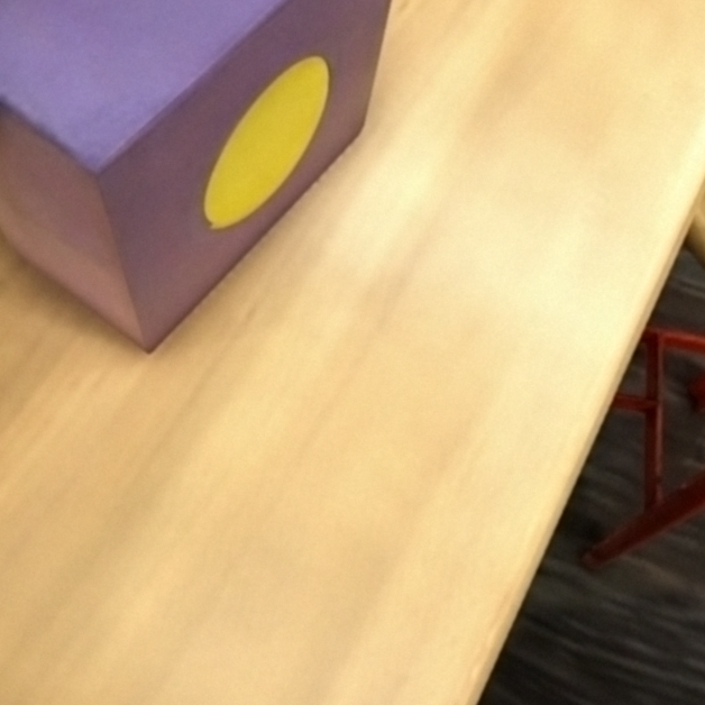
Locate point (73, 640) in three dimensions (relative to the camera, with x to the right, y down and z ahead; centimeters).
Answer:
(-5.0, 5.1, 17.0)

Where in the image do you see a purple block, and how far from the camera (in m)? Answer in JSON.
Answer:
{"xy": [161, 75], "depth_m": 0.123}

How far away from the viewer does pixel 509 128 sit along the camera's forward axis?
0.219 metres

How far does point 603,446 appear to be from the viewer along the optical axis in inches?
49.06

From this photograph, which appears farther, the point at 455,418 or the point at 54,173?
the point at 455,418

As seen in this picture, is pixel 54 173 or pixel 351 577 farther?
pixel 351 577

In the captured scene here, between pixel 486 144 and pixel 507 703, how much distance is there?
1032mm

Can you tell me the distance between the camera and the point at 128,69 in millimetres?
123

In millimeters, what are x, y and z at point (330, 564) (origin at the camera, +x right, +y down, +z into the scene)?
(-4, 40, 179)

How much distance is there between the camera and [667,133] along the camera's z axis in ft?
0.734

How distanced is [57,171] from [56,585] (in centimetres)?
8.3

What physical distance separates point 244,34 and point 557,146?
0.113 metres

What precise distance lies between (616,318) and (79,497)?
0.121 meters

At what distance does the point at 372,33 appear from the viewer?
173 millimetres

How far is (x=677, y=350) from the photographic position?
1309 millimetres

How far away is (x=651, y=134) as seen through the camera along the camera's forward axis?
22.3 cm

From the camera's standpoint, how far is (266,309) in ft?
0.641
